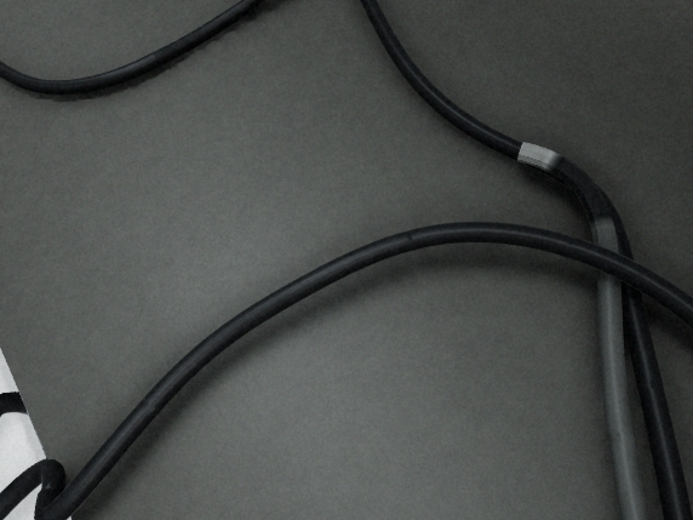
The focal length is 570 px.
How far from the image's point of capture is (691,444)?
0.382 feet

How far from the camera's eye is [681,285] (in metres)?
0.131

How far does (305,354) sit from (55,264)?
78mm

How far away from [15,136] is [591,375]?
0.183 meters

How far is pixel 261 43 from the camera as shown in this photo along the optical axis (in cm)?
18.8

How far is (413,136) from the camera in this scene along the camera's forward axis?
161mm

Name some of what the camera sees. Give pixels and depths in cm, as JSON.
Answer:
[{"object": "black cable", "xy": [55, 495], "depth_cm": 12.4}]

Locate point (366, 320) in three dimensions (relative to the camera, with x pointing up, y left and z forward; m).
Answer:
(-0.015, -0.005, 0.138)

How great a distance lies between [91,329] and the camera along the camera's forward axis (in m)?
0.147

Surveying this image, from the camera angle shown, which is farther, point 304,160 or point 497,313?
point 304,160

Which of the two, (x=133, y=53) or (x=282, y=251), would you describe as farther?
(x=133, y=53)

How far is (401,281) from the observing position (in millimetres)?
141

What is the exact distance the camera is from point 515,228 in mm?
128

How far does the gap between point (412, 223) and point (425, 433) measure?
53mm

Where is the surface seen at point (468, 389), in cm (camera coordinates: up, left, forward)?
(-2.9, -2.7, 12.7)

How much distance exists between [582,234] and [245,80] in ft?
0.364

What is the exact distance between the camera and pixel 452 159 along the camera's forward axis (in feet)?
0.511

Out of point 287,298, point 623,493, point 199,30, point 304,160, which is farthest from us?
point 199,30
